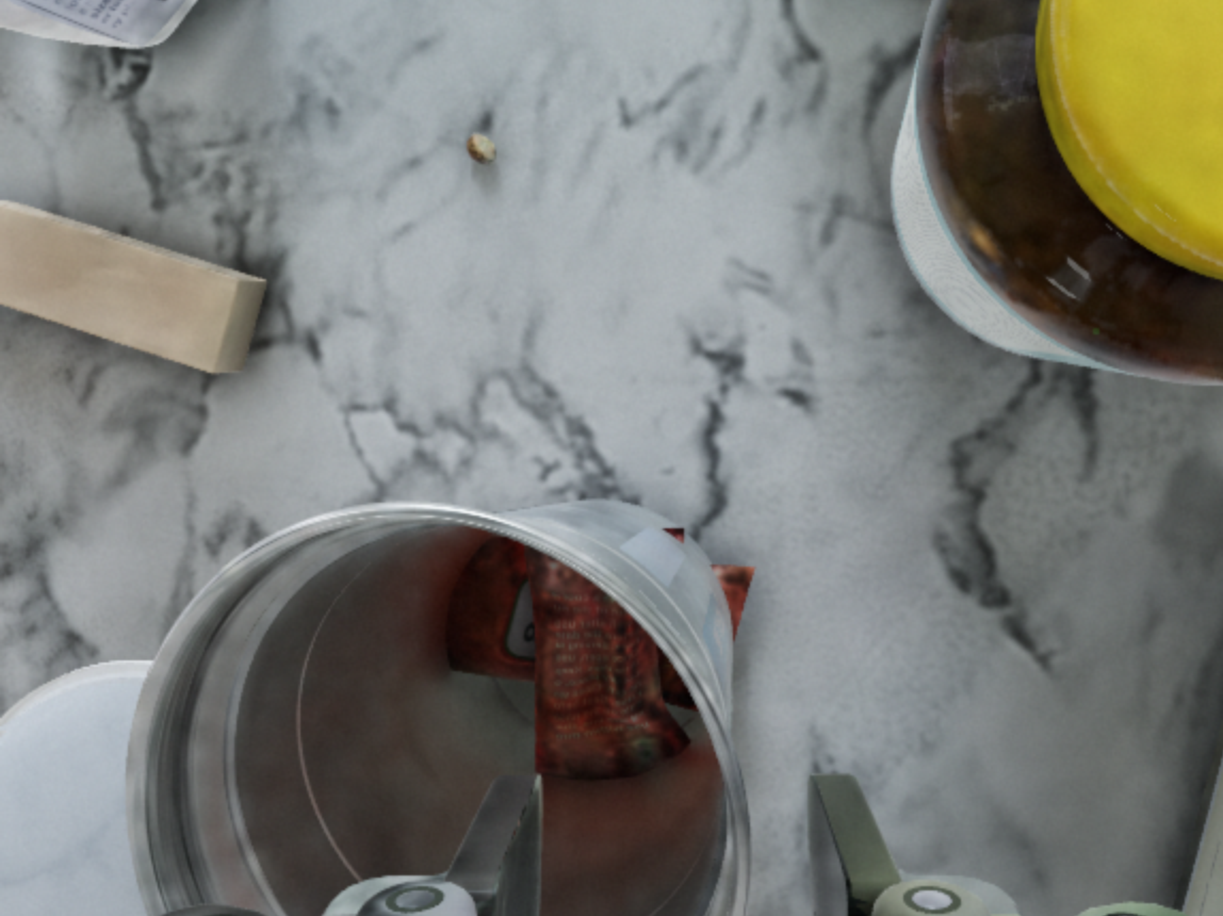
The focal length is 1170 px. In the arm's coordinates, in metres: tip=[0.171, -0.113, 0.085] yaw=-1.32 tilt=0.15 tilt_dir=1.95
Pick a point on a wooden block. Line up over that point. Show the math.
Wooden block: at (111, 295)
Going straight down, the gripper lands at: (726, 701)
Error right in the image ≈ -0.162 m
Error up in the image ≈ 0.081 m
Image right, in the arm's axes = (cos(yaw), sin(yaw)) = (cos(-1.32), sin(-1.32)) = (0.248, -0.969)
Image up, in the arm's axes = (-sin(yaw), cos(yaw)) = (0.969, 0.248)
Move = error right × image right + error up × image up = -0.162 × (0.248, -0.969) + 0.081 × (0.969, 0.248) = (0.038, 0.177) m
Target = tip + move = (0.171, -0.113) + (0.038, 0.177) = (0.209, 0.064) m
Distance to move = √(0.038² + 0.177²) = 0.181 m
Lined up before the move (within 0.02 m)? 0.181 ≥ 0.02, so no
